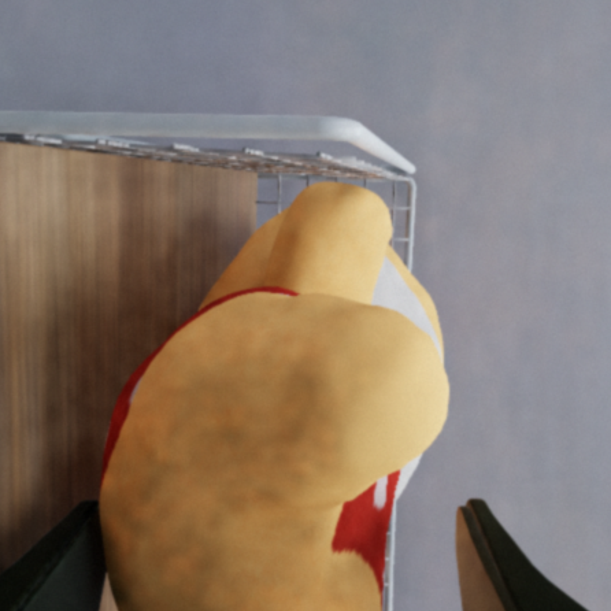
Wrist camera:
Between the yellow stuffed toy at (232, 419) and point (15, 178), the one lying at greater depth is point (15, 178).
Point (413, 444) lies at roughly 11.3 centimetres from the camera.
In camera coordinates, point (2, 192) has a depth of 13.7 centimetres.
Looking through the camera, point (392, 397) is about 10.9 centimetres away.
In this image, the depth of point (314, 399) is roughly 11.1 centimetres.
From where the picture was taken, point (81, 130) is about 12.9 centimetres away.
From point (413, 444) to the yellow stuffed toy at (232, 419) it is 3.0 centimetres.
